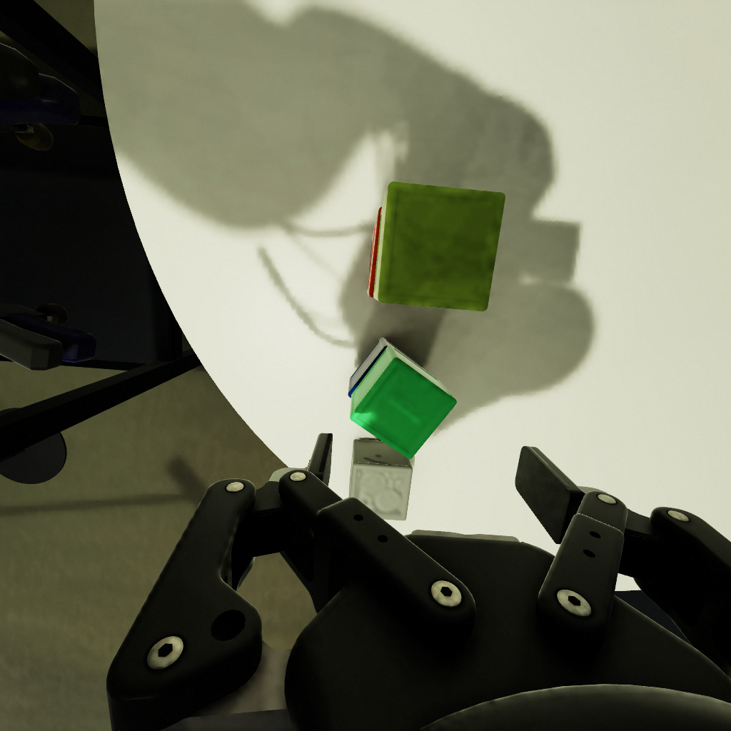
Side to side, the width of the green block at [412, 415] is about 7 centimetres.
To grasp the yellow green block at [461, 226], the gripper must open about 6 centimetres.
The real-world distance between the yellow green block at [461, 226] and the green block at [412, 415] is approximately 12 centimetres.
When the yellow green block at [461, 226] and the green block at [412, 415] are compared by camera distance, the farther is the green block.
